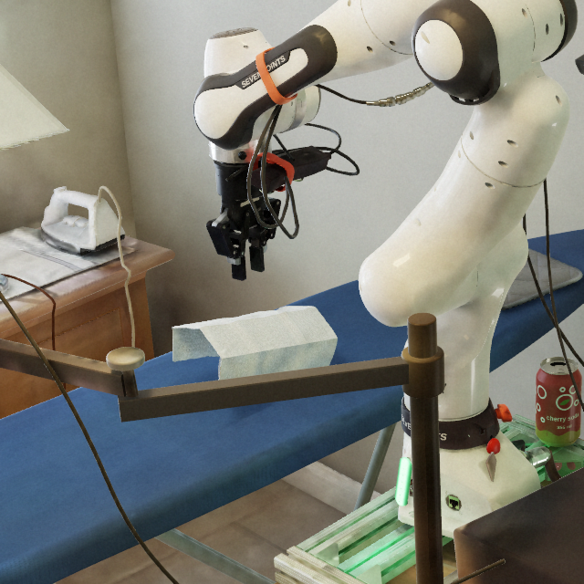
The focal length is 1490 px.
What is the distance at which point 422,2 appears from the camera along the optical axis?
1.702 m

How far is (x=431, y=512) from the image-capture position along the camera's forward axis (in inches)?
62.85

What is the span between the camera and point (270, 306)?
3.540 metres

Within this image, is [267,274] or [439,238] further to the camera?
[267,274]

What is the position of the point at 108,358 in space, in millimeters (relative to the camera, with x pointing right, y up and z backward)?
(-181, -65, -1468)

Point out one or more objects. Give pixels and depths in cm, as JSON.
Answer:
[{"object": "white clothes iron", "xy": [68, 229], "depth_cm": 340.5}]

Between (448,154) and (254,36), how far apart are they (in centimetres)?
99.4

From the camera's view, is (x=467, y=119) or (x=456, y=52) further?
(x=467, y=119)

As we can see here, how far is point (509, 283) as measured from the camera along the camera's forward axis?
1.899m

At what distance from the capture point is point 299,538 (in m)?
3.469

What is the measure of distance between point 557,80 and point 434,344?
1.260 metres

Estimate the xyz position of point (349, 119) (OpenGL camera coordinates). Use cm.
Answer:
(12.1, 36.0, -311.6)

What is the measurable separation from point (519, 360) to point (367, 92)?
628 mm

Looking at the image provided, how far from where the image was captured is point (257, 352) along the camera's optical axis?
83.28 inches

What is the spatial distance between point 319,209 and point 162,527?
1.411m

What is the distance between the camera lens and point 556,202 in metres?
2.754

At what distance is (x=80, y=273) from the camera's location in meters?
3.289

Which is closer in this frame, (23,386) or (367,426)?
(367,426)
